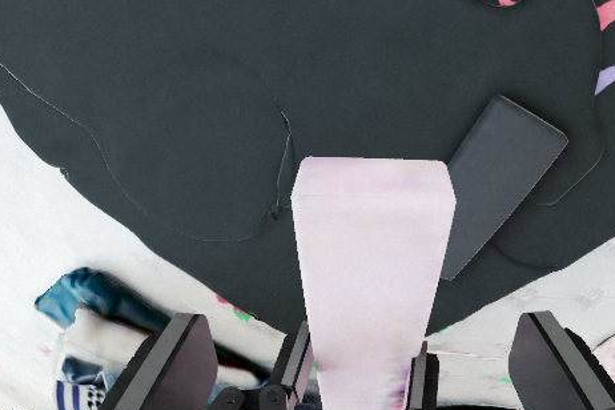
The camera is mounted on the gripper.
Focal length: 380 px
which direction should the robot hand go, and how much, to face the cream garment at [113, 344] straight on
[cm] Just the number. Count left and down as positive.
29.3, 22.4

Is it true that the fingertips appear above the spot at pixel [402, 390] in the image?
Yes

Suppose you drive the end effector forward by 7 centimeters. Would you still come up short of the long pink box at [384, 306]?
No

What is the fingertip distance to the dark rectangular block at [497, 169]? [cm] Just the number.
20.3

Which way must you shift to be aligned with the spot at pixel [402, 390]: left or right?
right

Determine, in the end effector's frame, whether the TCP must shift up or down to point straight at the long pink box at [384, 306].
down

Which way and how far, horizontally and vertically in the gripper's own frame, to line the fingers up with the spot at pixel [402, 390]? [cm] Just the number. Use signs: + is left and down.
-2.3, 9.4

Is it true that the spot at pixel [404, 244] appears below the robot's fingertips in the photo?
No

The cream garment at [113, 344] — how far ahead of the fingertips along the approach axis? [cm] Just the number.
22.0

